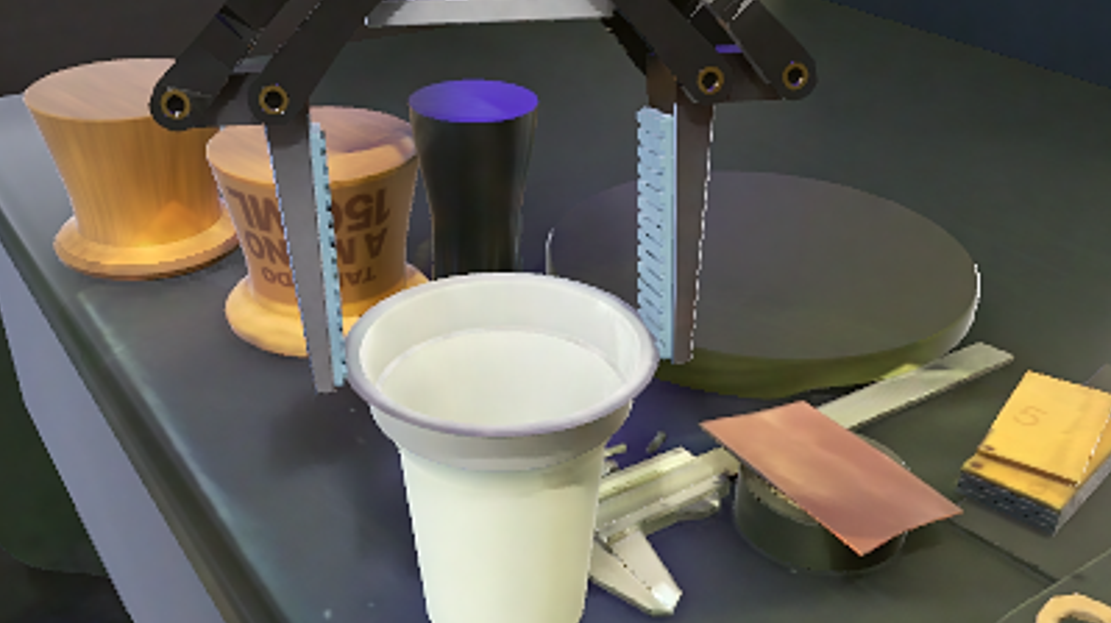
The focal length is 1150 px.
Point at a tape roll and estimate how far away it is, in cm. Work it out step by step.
Pixel: (761, 518)
Endpoints: (735, 502), (882, 561)
Size in pixels = √((882 − 735)² + (561 − 502)²) = 158 px
True size ≈ 5.0 cm
Depth = focal length × true size / size in pixels = 1150 × 5.0 / 158 = 36.4 cm
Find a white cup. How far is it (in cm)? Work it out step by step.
Pixel: (566, 354)
Endpoints: (473, 275), (584, 600)
Size in pixels = √((584 − 473)² + (600 − 275)²) = 343 px
True size ≈ 9.6 cm
Depth = focal length × true size / size in pixels = 1150 × 9.6 / 343 = 32.2 cm
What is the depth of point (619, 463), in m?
0.422
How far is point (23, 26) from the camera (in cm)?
85.0
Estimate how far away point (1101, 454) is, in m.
0.404
